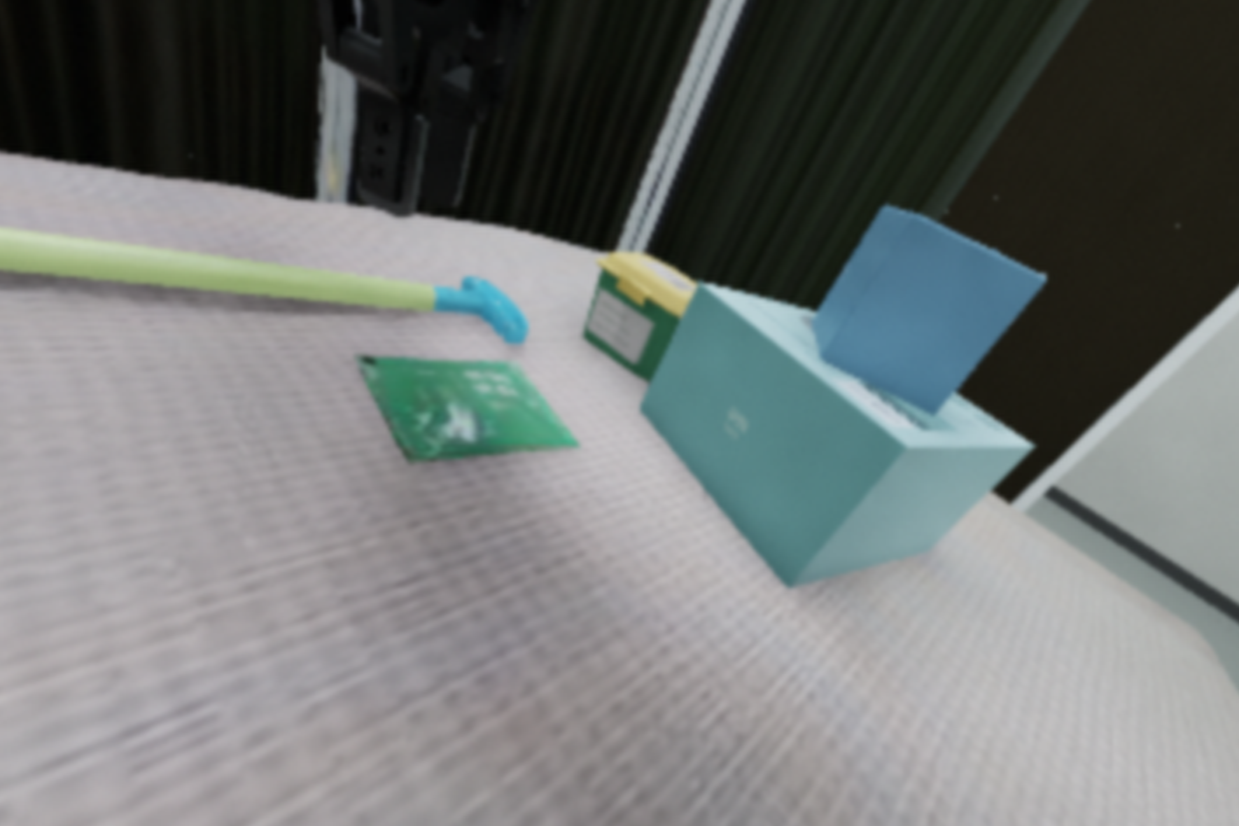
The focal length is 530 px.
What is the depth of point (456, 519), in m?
0.226
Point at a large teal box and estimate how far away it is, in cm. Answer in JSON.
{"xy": [827, 453], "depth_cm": 25.6}
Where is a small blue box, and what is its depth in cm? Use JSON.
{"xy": [922, 292], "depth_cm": 25.9}
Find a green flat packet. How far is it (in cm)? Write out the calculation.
Pixel: (453, 421)
Edge pixels: (378, 409), (559, 417)
Apparent span = √((559 - 378)² + (417 - 409)²) = 181 px
Physical span ≈ 9.9 cm
Depth = focal length × physical span / apparent span = 530 × 9.9 / 181 = 29.0 cm
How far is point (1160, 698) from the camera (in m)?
0.337
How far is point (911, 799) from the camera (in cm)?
20.2
